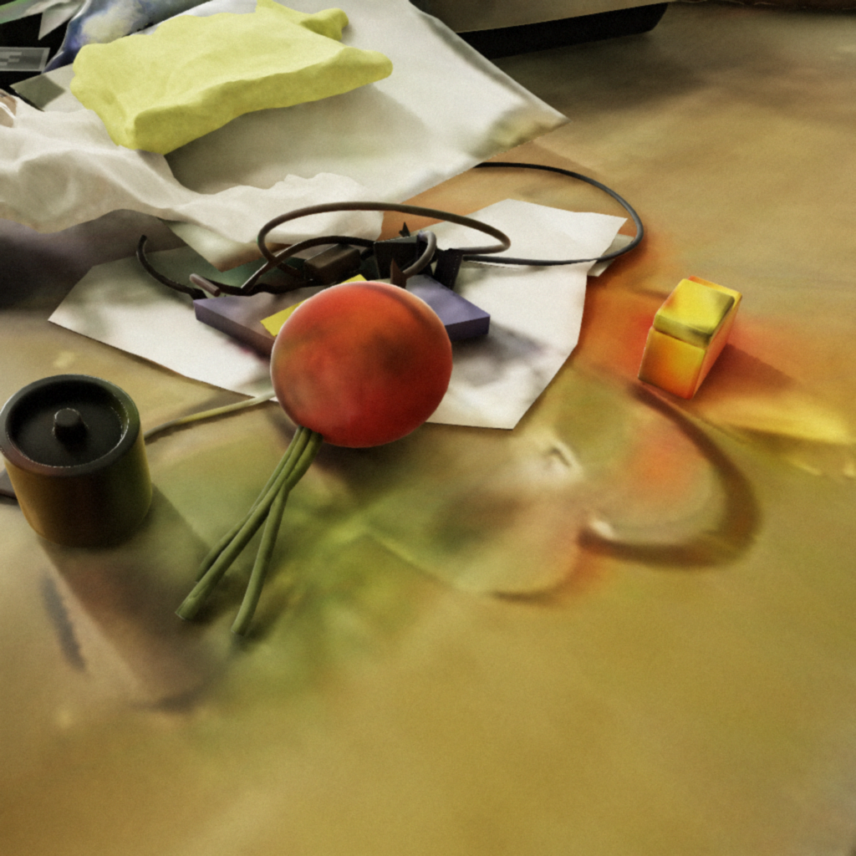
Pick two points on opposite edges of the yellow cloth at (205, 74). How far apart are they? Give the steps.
Physical span ≈ 18.3 cm
Edge pixels: (92, 110), (340, 32)
Apparent span = √((340 - 92)² + (110 - 32)²) = 260 px
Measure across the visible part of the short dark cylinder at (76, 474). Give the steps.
Physical span ≈ 7.3 cm
Edge pixels: (59, 374), (90, 547)
Apparent span = √((90 - 59)² + (547 - 374)²) = 176 px
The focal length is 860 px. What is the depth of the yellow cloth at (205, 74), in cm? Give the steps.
Depth = focal length × physical span / apparent span = 860 × 18.3 / 260 = 60.5 cm
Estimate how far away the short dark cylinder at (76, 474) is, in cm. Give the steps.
Depth = focal length × physical span / apparent span = 860 × 7.3 / 176 = 35.7 cm
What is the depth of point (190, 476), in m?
0.40
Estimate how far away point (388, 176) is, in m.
0.54
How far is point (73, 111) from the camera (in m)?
0.56
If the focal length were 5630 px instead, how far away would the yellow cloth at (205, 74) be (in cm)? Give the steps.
Depth = focal length × physical span / apparent span = 5630 × 18.3 / 260 = 396.3 cm
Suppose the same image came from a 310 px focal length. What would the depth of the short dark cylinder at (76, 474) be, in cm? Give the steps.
Depth = focal length × physical span / apparent span = 310 × 7.3 / 176 = 12.9 cm
